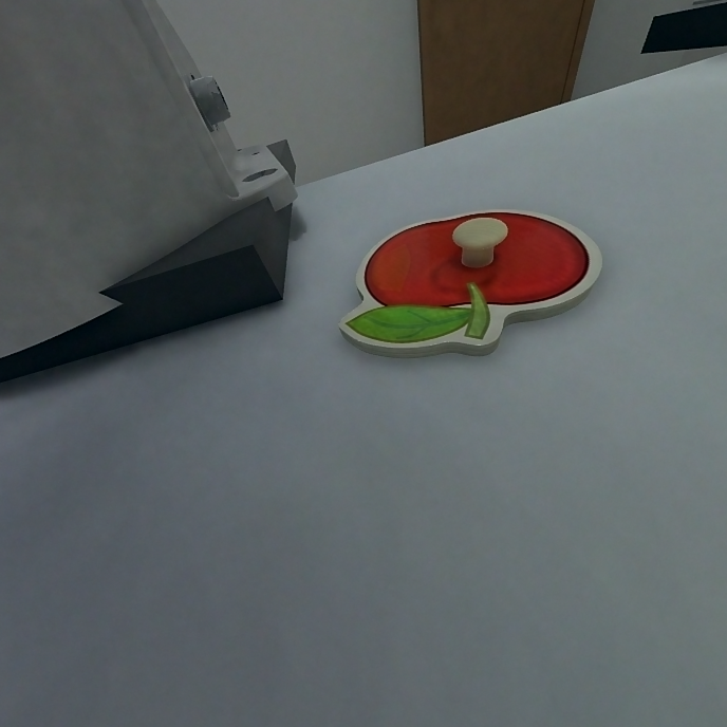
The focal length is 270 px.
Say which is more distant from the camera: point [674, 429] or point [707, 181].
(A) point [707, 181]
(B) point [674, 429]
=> A
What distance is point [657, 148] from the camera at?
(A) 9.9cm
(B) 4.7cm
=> A
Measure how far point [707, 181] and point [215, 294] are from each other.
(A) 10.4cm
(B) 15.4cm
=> B
